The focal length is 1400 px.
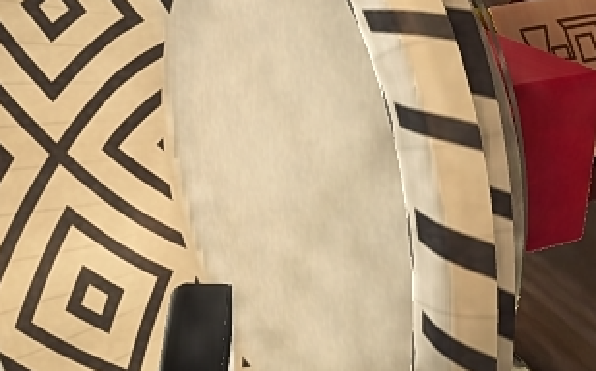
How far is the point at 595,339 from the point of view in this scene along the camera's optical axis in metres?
0.431

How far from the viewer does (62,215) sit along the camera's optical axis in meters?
0.272

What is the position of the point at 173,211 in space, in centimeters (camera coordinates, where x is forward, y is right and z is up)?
(27.2, -2.4, -0.5)

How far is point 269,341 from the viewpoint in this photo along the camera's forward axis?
0.838 feet

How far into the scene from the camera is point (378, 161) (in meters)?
0.220

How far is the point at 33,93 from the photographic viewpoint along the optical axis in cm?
26.7

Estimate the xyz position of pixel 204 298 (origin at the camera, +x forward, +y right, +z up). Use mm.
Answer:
(154, -10, -12)

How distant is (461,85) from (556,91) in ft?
0.214

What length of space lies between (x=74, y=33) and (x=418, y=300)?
121 millimetres

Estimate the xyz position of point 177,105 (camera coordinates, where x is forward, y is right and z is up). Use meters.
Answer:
(0.267, -0.023, 0.015)

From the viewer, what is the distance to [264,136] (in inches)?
9.68

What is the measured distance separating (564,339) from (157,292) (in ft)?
0.676

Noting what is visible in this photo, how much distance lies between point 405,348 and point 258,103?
0.052 meters

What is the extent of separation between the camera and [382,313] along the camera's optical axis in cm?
22.6

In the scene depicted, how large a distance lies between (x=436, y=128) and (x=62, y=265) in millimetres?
131

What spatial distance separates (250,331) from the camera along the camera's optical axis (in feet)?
0.852

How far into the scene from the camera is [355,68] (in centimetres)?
22.1
